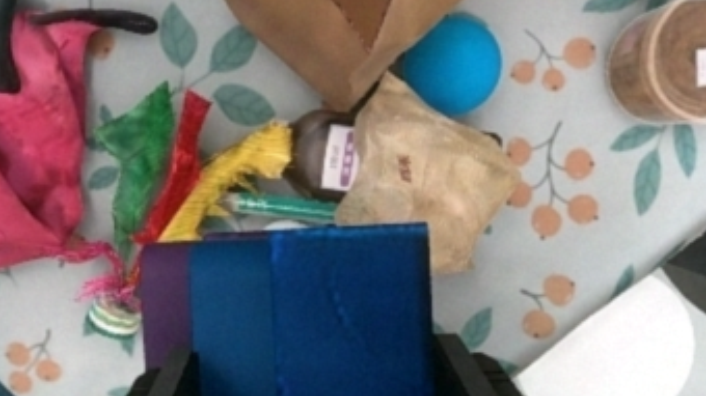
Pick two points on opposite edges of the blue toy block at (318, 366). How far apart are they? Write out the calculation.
Physical size ≈ 5.2 cm
Edges: (199, 372), (433, 362)
Size in the image = sqrt((433 - 199)^2 + (372 - 362)^2) = 234 px
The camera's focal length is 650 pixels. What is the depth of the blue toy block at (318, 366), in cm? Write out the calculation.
Depth = focal length * physical size / size in the image = 650 * 5.2 / 234 = 14.4 cm
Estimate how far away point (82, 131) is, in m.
0.471
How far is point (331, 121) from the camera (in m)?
0.424
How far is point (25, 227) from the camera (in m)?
0.427
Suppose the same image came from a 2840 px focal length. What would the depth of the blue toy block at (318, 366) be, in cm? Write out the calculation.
Depth = focal length * physical size / size in the image = 2840 * 5.2 / 234 = 63.1 cm
